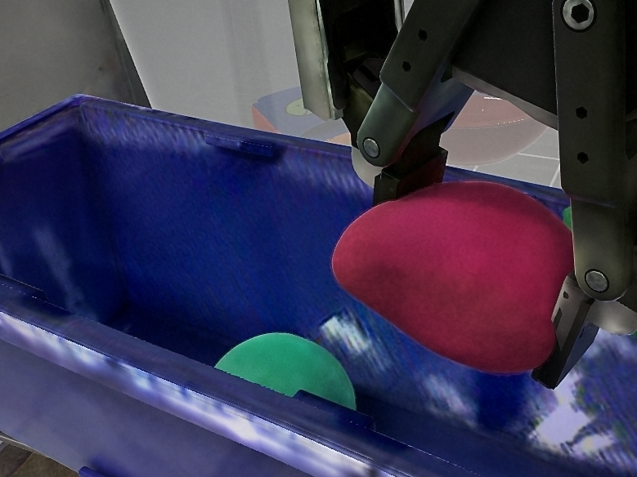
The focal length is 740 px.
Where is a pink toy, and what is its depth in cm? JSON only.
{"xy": [465, 298], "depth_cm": 17.3}
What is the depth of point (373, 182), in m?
0.197
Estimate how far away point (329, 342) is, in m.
0.369
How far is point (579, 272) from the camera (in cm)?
15.8
